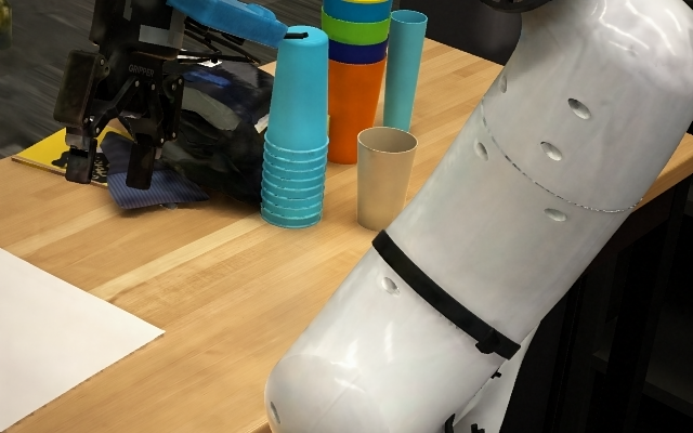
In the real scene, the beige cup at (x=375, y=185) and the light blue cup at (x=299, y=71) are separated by 17 centimetres, point to point.
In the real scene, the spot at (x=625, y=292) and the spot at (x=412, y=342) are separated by 135 centimetres, point to point.
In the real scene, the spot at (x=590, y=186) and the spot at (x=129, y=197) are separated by 98 centimetres, point to point.
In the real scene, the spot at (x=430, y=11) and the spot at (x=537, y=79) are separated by 175 centimetres, point to point.
